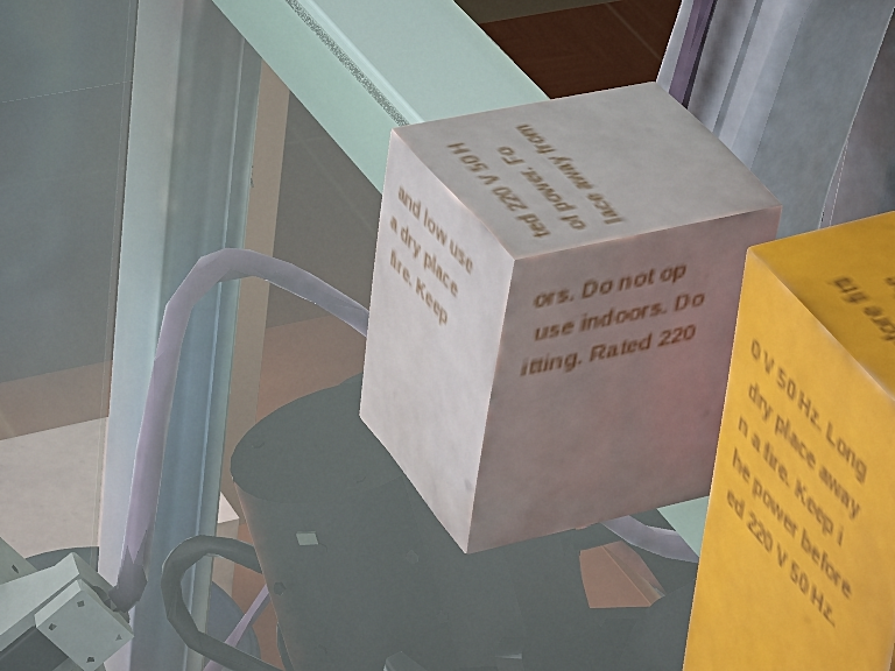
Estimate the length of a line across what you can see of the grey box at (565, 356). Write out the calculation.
Real size ≈ 8.7 cm
Endpoints: (547, 534), (593, 92)
Size in pixels = sqrt((593 - 547)^2 + (534 - 92)^2) = 444 px
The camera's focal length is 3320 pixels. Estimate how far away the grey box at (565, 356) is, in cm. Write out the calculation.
Distance from the camera = focal length * real size / size in pixels = 3320 * 8.7 / 444 = 65.1 cm
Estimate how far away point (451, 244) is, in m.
0.624
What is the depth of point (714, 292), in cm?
63.4
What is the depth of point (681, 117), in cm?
65.2
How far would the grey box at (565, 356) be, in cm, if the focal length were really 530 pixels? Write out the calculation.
Distance from the camera = focal length * real size / size in pixels = 530 * 8.7 / 444 = 10.4 cm
